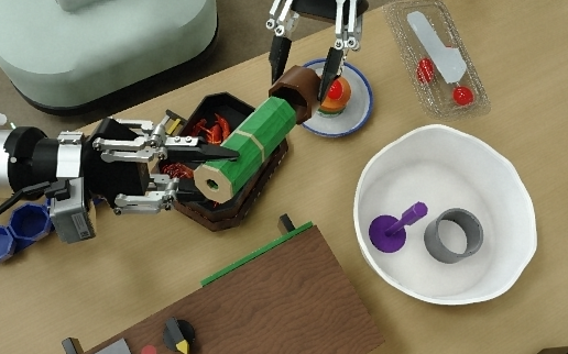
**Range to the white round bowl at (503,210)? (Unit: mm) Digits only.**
726

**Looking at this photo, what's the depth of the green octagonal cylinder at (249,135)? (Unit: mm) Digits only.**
502

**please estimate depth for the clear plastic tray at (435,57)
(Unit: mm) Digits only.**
795

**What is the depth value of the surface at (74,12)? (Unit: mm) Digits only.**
1358

